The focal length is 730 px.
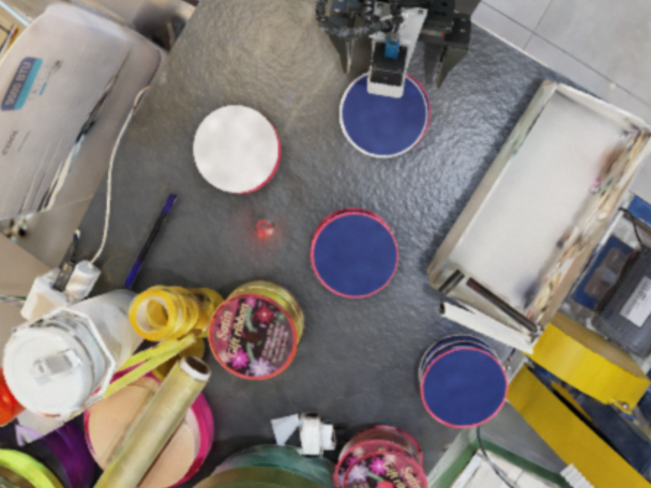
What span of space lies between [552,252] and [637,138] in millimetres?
164

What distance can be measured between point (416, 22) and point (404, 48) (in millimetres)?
48

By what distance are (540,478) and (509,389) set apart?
1.050ft

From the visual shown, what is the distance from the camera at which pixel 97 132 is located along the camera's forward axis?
4.502 feet

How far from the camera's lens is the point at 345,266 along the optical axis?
81.6 centimetres

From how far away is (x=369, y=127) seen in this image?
0.791 m

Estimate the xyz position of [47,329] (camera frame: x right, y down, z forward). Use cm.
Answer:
(-25.8, 8.6, 65.0)

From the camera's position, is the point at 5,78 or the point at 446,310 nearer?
the point at 446,310

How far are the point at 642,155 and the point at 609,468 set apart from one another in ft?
1.499

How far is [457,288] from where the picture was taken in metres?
0.800

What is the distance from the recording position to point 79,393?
2.149 feet

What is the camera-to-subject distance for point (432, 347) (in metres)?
0.850

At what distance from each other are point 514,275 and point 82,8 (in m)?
1.030

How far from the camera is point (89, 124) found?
4.312 feet

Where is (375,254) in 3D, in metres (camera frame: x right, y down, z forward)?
(0.055, 0.012, 0.811)

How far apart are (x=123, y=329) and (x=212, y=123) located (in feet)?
0.814

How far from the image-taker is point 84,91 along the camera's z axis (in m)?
1.201

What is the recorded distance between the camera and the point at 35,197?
4.168 feet

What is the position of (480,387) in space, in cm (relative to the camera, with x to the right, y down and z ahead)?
(16.9, 16.4, 79.6)
